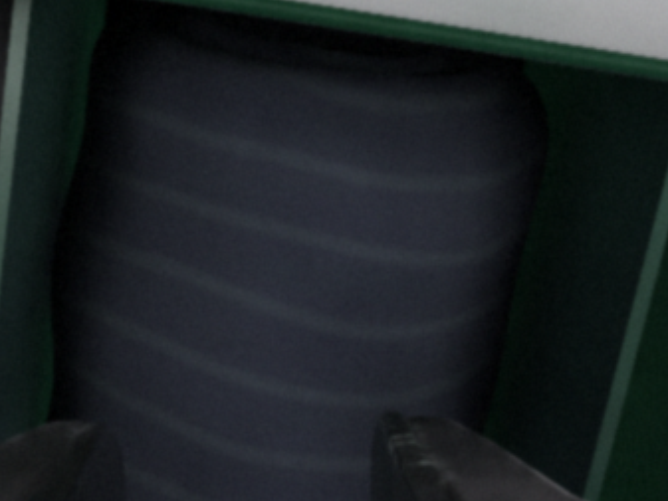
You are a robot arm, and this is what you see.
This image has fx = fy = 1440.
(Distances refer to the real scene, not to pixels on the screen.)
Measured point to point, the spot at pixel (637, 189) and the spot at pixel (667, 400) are 0.086 meters apart.
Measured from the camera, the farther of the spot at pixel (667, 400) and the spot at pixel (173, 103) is the spot at pixel (667, 400).
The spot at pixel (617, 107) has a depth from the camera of 0.151 meters.
